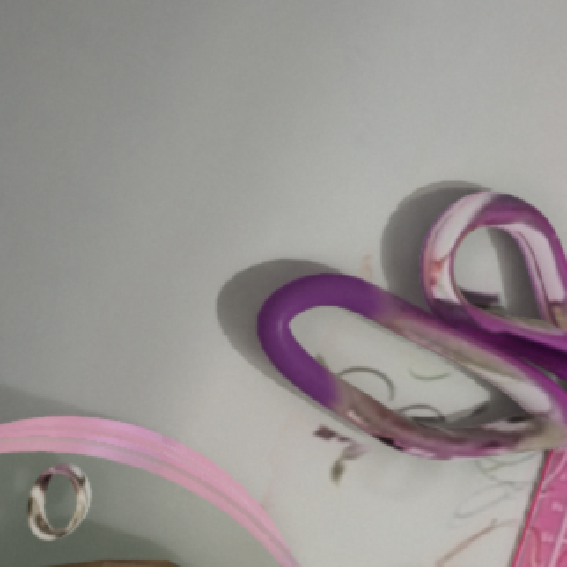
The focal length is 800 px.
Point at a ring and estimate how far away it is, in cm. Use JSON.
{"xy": [36, 522], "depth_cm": 23.1}
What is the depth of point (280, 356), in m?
0.228
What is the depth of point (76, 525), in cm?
23.5
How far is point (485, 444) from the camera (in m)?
0.232
